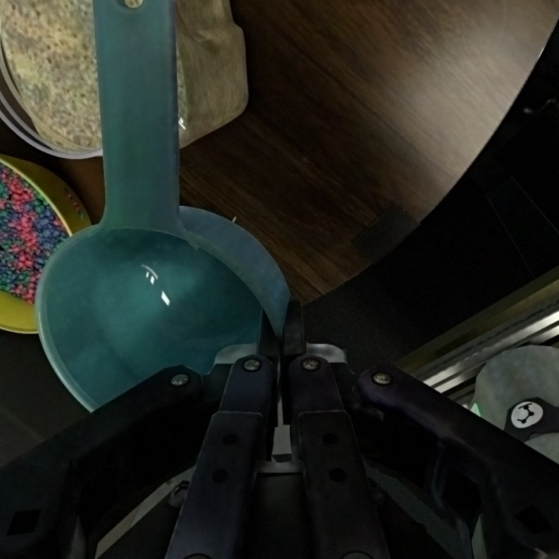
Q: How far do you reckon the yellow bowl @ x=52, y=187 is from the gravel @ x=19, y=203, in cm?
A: 5.3
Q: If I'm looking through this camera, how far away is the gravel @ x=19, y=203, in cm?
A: 39.7
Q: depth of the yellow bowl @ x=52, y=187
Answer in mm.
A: 368
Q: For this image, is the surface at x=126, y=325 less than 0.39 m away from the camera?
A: yes
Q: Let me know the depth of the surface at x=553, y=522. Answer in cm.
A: 7.8
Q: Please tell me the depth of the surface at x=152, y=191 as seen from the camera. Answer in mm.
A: 127
